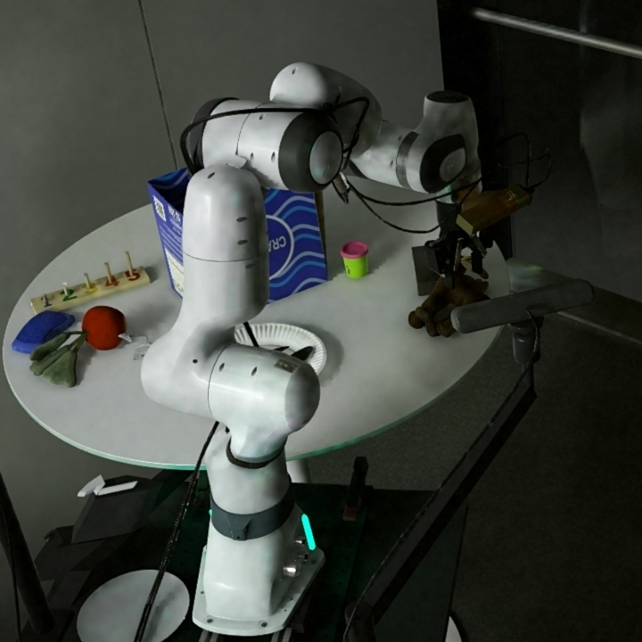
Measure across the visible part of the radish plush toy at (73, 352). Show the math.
Physical span ≈ 17.2 cm
Edge pixels: (42, 376), (124, 315)
Span in pixels = √((124 − 42)² + (376 − 315)²) = 102 px
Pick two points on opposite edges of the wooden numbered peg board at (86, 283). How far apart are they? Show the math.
Physical span ≈ 21.0 cm
Edge pixels: (30, 302), (140, 265)
Span in pixels = √((140 − 30)² + (302 − 265)²) = 116 px
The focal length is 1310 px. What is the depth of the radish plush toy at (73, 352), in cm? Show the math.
Depth = focal length × physical span ÷ span in pixels = 1310 × 17.2 ÷ 102 = 220.9 cm
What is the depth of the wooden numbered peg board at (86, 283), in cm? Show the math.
Depth = focal length × physical span ÷ span in pixels = 1310 × 21.0 ÷ 116 = 237.2 cm
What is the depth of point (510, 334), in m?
4.080
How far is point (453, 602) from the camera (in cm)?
319.2
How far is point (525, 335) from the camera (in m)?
1.596
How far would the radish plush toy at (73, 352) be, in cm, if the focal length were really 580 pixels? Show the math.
Depth = focal length × physical span ÷ span in pixels = 580 × 17.2 ÷ 102 = 97.8 cm
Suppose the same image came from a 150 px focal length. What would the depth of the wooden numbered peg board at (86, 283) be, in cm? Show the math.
Depth = focal length × physical span ÷ span in pixels = 150 × 21.0 ÷ 116 = 27.2 cm
